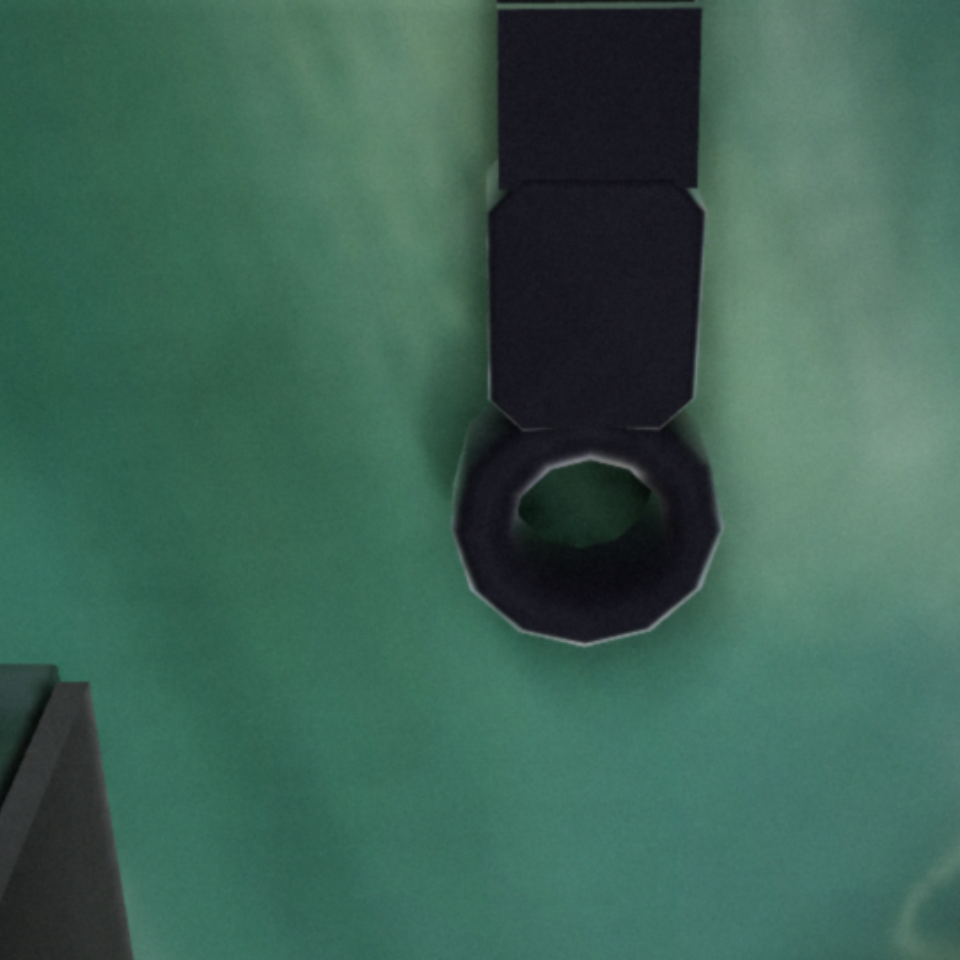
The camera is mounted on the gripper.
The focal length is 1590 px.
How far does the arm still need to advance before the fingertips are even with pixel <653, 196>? 1.8 inches
